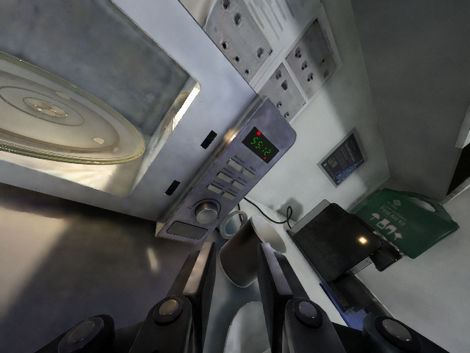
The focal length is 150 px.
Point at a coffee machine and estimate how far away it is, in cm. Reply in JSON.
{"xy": [339, 231], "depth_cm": 55.2}
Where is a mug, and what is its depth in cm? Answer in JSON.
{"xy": [238, 261], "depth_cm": 25.9}
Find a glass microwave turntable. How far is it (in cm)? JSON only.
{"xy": [72, 127], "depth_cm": 22.2}
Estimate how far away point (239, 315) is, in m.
0.208
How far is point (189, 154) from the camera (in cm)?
19.7
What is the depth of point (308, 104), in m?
0.545
